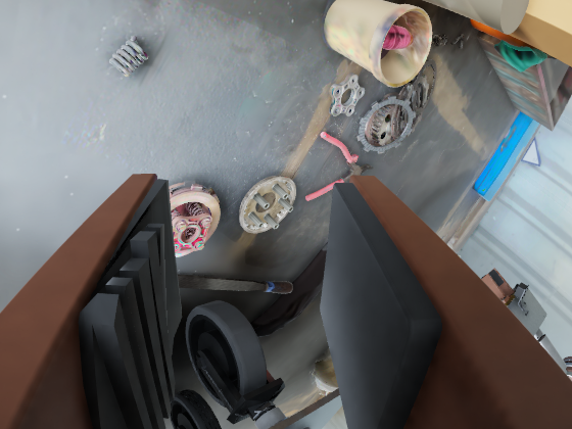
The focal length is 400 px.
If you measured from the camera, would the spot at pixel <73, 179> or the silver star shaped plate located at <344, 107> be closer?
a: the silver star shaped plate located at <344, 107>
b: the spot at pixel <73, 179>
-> b
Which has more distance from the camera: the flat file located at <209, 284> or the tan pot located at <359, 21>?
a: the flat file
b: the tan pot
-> a
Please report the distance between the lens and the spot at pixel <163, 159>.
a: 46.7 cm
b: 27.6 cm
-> a
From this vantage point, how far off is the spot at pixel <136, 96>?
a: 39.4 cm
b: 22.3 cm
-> a
